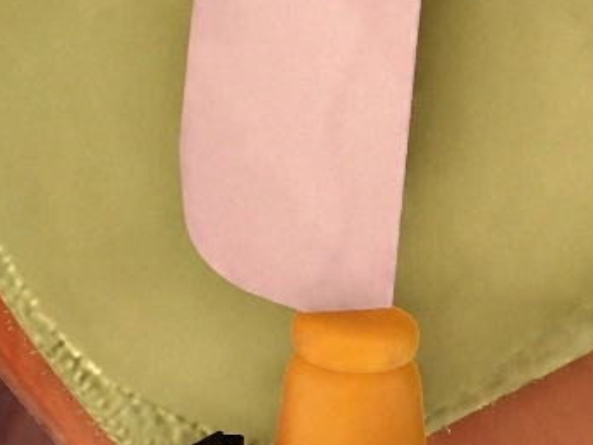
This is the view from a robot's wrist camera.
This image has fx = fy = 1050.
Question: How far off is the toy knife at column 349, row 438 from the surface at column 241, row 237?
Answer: Approx. 2.7 cm

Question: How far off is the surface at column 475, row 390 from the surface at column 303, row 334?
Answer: Approx. 5.4 cm

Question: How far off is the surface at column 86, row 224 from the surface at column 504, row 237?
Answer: Approx. 6.2 cm

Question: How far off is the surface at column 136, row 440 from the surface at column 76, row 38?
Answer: Approx. 6.4 cm

